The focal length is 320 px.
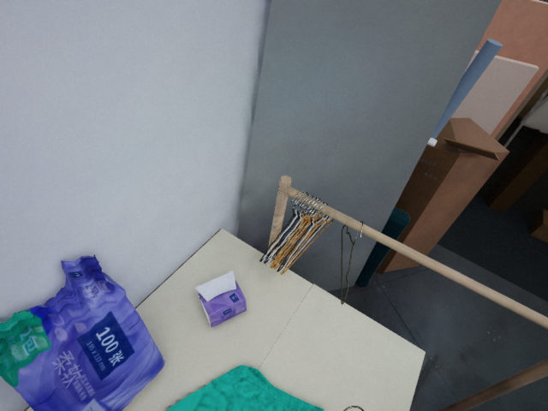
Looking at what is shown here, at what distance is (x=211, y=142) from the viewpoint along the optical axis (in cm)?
86.6

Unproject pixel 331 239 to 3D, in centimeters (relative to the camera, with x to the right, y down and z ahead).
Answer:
(28.2, 16.5, 156.0)

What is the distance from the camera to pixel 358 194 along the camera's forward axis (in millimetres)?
1371

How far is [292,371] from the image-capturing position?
88.7 cm

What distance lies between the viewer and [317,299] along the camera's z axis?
3.446ft

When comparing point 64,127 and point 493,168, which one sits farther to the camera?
point 493,168

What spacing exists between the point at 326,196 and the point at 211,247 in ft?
1.676

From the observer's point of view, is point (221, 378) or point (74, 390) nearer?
point (74, 390)

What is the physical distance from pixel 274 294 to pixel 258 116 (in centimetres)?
56.1

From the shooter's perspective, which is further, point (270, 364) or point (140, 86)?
point (270, 364)

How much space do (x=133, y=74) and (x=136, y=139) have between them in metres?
0.130

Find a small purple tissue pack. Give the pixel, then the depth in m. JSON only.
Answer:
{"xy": [230, 300], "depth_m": 0.938}

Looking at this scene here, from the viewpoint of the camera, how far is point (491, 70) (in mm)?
1700

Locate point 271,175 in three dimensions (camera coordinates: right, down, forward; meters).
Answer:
(-0.011, -0.105, 1.140)

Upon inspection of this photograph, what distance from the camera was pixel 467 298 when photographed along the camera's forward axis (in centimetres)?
207.4

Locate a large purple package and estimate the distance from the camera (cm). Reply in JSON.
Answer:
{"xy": [92, 326], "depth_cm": 66.9}

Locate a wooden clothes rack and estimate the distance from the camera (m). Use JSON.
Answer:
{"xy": [512, 305], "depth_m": 0.752}

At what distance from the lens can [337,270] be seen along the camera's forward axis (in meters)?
1.804

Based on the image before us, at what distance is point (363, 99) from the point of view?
1.026 m

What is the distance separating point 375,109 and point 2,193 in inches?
39.26
